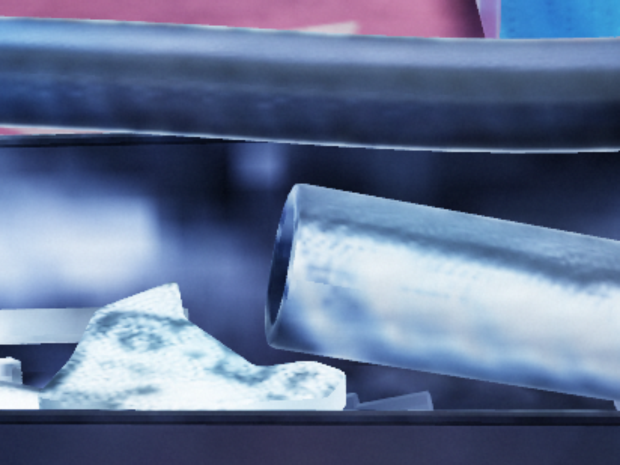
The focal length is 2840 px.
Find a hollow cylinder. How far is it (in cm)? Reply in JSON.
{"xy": [537, 325], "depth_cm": 51.2}
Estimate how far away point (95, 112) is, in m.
0.463
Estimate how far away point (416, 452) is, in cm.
46.3
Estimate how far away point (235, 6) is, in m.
0.857
